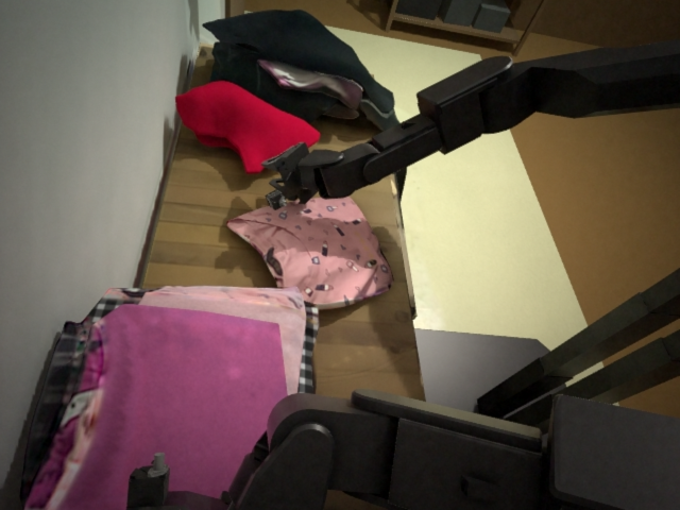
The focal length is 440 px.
the crumpled dark garment @ (x=285, y=38) camera depth (inches) = 40
the red crumpled garment @ (x=206, y=106) camera range (inches) = 36
measured depth of the pale pink folded garment @ (x=286, y=302) (inches) = 23
deeper object, the spot at pixel (x=290, y=80) vs the spot at pixel (x=115, y=310) = spot at pixel (x=290, y=80)
